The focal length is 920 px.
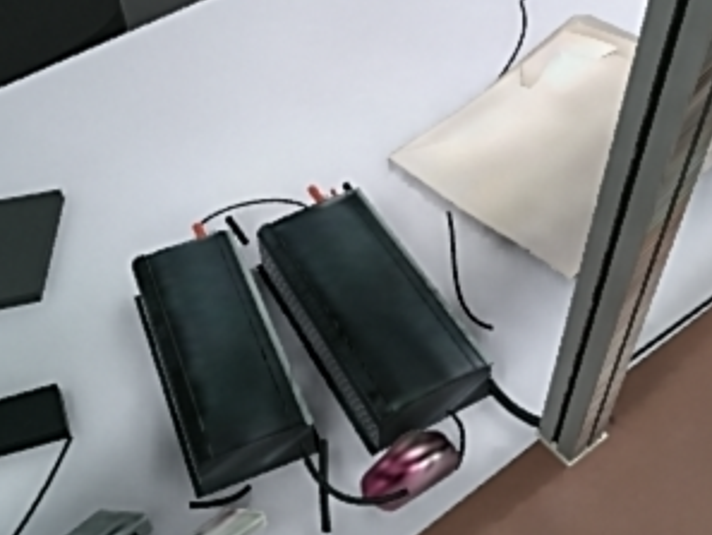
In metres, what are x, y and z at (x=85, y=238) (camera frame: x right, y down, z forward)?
(-0.282, -0.031, 0.970)

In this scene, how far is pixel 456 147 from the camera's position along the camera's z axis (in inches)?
39.74

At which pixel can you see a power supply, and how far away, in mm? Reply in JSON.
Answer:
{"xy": [243, 373], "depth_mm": 789}

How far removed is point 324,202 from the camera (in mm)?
912

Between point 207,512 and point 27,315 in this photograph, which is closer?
point 207,512

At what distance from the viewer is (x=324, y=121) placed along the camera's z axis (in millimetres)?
1073

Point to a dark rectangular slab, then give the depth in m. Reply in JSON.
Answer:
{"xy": [15, 267], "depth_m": 0.928}

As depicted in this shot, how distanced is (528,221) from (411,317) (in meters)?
0.199

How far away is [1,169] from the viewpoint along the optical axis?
1.042 meters

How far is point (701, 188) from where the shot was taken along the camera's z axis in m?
0.981

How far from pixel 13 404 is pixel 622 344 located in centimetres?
52.5

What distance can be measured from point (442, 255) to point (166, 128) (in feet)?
1.215

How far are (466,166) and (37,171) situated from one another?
1.568 ft

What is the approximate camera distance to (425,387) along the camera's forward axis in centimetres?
77.2

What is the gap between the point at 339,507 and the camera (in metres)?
0.768

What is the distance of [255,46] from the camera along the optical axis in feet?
3.830

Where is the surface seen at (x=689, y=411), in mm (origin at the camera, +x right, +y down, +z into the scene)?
(297, 128, 808)

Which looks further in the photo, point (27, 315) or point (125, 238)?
point (125, 238)
